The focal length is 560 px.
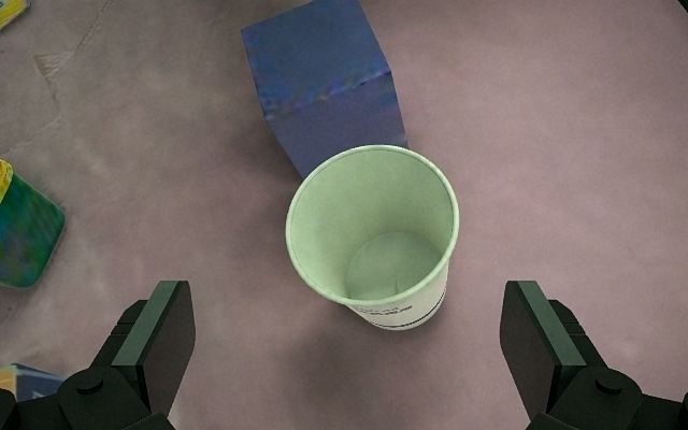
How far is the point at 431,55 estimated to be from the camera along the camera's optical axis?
0.372 metres

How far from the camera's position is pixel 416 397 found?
28.5 cm

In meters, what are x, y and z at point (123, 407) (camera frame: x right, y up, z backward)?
(-0.041, -0.036, -0.104)

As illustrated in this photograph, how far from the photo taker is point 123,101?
0.417m

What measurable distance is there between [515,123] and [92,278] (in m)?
0.280

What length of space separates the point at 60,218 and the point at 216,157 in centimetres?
11.2

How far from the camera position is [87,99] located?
0.427 meters

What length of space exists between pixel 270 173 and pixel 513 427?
0.203 m

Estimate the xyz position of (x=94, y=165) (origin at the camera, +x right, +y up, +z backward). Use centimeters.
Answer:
(-17.7, 3.5, -39.8)

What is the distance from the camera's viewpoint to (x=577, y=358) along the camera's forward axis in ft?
0.389

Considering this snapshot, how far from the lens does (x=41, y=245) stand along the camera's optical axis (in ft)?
1.185

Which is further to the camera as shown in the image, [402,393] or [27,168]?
[27,168]

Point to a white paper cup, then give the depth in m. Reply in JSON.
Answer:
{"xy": [388, 233], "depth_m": 0.316}

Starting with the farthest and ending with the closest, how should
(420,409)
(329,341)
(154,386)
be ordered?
(329,341) → (420,409) → (154,386)

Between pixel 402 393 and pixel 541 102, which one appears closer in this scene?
pixel 402 393

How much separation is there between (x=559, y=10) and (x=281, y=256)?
0.783ft

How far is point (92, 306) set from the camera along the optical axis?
0.349m

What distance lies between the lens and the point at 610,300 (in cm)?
28.3
